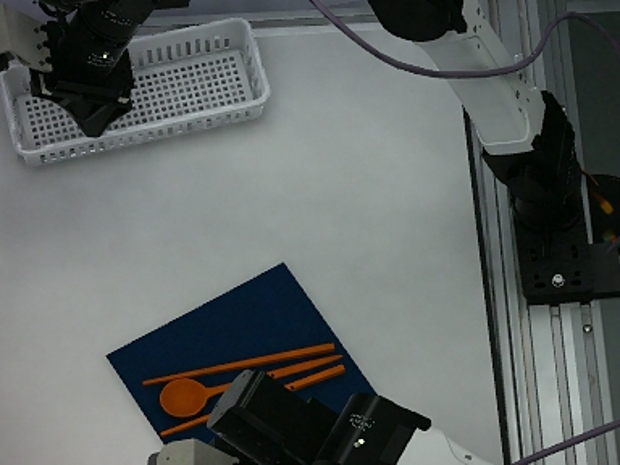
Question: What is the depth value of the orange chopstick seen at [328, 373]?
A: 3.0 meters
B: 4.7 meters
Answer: A

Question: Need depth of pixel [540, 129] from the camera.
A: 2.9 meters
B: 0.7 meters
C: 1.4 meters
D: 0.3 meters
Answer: A

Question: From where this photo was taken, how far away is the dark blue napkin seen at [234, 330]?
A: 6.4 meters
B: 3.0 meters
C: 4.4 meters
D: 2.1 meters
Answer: B

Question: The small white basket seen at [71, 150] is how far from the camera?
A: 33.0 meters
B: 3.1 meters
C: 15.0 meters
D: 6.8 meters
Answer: B

